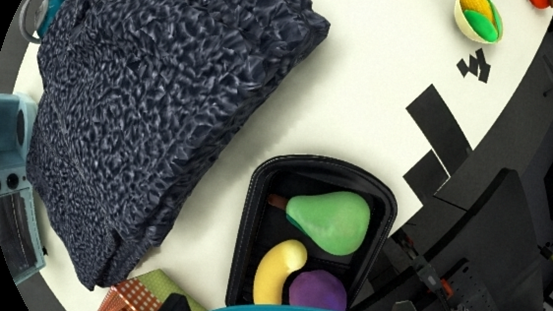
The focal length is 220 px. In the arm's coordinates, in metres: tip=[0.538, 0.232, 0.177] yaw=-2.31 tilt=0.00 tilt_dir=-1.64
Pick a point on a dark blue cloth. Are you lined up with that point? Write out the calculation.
Dark blue cloth: pixel (153, 31)
Where the gripper would land: (298, 209)
Gap right in the image ≈ -0.119 m
Gap up in the image ≈ 0.158 m
Image right, in the arm's axes = (cos(yaw), sin(yaw)) = (cos(-2.31), sin(-2.31)) = (-0.674, -0.739)
Image up, in the arm's axes = (-sin(yaw), cos(yaw)) = (0.739, -0.674)
Move = gap right · image right + gap up · image up = -0.119 · (-0.674, -0.739) + 0.158 · (0.739, -0.674) = (0.197, -0.019) m
Target = tip + move = (0.538, 0.232) + (0.197, -0.019) = (0.735, 0.213) m
Length of the move = √(0.197² + (-0.019)²) = 0.198 m
Lined up (within 0.02 m)? 0.198 ≥ 0.02, so no
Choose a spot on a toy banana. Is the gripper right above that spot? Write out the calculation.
Toy banana: pixel (285, 255)
Where the gripper would land: (298, 209)
Gap right in the image ≈ -0.013 m
Gap up in the image ≈ -0.045 m
Image right, in the arm's axes = (cos(yaw), sin(yaw)) = (cos(-2.31), sin(-2.31)) = (-0.674, -0.739)
Image up, in the arm's axes = (-sin(yaw), cos(yaw)) = (0.739, -0.674)
Move = gap right · image right + gap up · image up = -0.013 · (-0.674, -0.739) + (-0.045) · (0.739, -0.674) = (-0.024, 0.040) m
Target = tip + move = (0.538, 0.232) + (-0.024, 0.040) = (0.514, 0.272) m
Length of the move = √((-0.024)² + 0.040²) = 0.047 m
Lined up (within 0.02 m)? 0.047 ≥ 0.02, so no
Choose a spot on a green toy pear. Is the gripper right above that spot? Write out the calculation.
Green toy pear: pixel (350, 215)
Where the gripper would land: (298, 209)
Gap right in the image ≈ 0.045 m
Gap up in the image ≈ 0.002 m
Image right, in the arm's axes = (cos(yaw), sin(yaw)) = (cos(-2.31), sin(-2.31)) = (-0.674, -0.739)
Image up, in the arm's axes = (-sin(yaw), cos(yaw)) = (0.739, -0.674)
Move = gap right · image right + gap up · image up = 0.045 · (-0.674, -0.739) + 0.002 · (0.739, -0.674) = (-0.029, -0.035) m
Target = tip + move = (0.538, 0.232) + (-0.029, -0.035) = (0.509, 0.197) m
Length of the move = √((-0.029)² + (-0.035)²) = 0.045 m
Lined up (within 0.02 m)? 0.045 ≥ 0.02, so no
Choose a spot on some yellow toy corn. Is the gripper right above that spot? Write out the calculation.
Yellow toy corn: pixel (473, 4)
Where the gripper would land: (298, 209)
Gap right in the image ≈ 0.202 m
Gap up in the image ≈ 0.227 m
Image right, in the arm's axes = (cos(yaw), sin(yaw)) = (cos(-2.31), sin(-2.31)) = (-0.674, -0.739)
Image up, in the arm's axes = (-sin(yaw), cos(yaw)) = (0.739, -0.674)
Move = gap right · image right + gap up · image up = 0.202 · (-0.674, -0.739) + 0.227 · (0.739, -0.674) = (0.032, -0.302) m
Target = tip + move = (0.538, 0.232) + (0.032, -0.302) = (0.570, -0.070) m
Length of the move = √(0.032² + (-0.302)²) = 0.304 m
Lined up (within 0.02 m)? 0.304 ≥ 0.02, so no
